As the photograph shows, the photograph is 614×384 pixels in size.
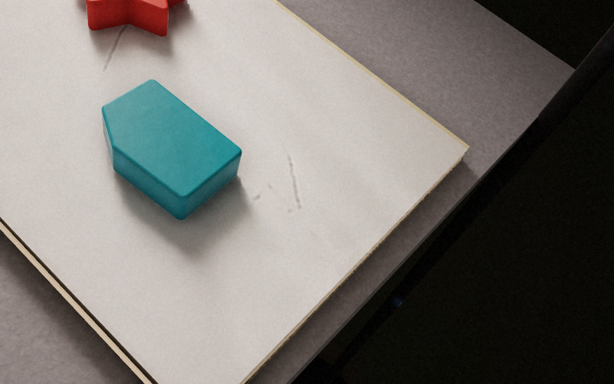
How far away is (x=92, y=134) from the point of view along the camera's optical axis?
0.25 m

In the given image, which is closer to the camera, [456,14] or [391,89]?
[391,89]

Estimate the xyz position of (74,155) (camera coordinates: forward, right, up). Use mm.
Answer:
(245, -103, 16)

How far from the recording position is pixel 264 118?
28.6cm

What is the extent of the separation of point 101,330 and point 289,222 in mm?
90

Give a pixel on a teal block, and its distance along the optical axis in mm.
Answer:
(181, 178), 230 mm

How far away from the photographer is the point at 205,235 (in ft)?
0.78

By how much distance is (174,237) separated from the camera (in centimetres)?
23.3

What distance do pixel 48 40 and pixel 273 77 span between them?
0.386ft

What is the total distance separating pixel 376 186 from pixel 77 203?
14.0 centimetres

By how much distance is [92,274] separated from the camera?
0.21 metres

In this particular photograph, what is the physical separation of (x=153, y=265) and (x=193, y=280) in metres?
0.02

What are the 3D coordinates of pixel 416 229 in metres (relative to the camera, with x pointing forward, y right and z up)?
(0.283, 0.057, -0.019)

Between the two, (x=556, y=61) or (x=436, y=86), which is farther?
(x=556, y=61)

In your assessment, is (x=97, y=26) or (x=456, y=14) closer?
(x=97, y=26)

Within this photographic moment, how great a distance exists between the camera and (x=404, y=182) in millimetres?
283

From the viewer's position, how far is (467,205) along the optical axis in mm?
440

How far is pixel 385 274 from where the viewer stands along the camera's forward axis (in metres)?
0.26
